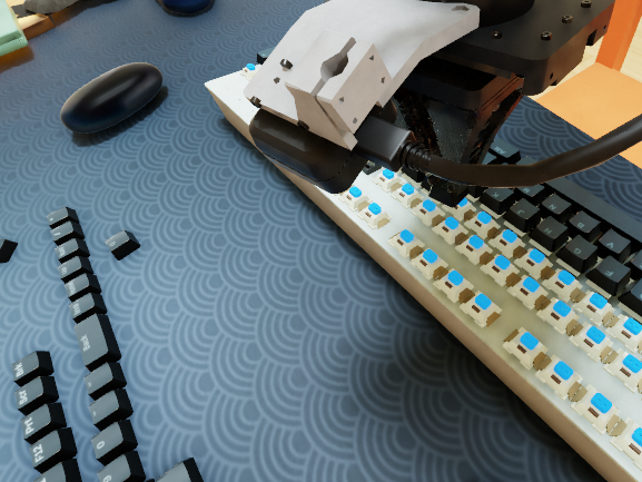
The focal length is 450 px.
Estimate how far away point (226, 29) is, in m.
0.52
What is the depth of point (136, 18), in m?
0.55
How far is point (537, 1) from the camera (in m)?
0.18
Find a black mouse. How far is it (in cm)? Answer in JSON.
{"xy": [142, 85], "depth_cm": 41.8}
